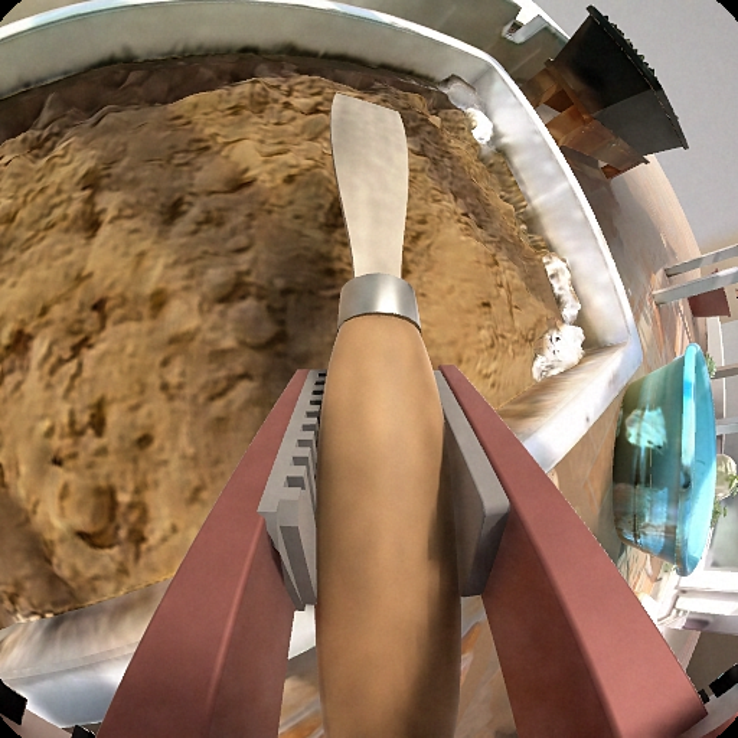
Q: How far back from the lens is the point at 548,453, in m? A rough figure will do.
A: I'd say 0.12 m.
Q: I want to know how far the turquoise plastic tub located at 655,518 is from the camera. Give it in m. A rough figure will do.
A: The depth is 0.31 m.
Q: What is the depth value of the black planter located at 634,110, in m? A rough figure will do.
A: Roughly 0.29 m from the viewpoint.
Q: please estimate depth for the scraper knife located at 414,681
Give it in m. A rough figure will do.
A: Its depth is about 0.03 m.
